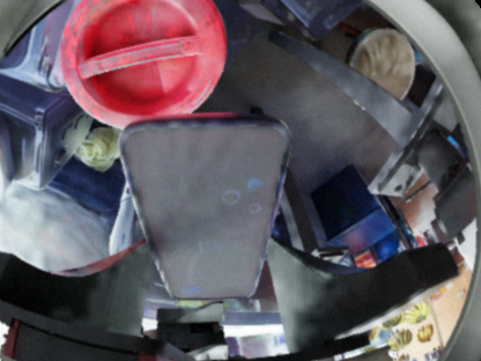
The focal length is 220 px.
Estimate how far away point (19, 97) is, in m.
0.196
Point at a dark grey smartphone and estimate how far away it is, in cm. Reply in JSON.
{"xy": [227, 207], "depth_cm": 11.7}
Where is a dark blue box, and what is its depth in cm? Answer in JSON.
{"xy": [349, 204], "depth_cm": 135.0}
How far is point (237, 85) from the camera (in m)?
0.973
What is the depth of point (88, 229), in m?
0.475
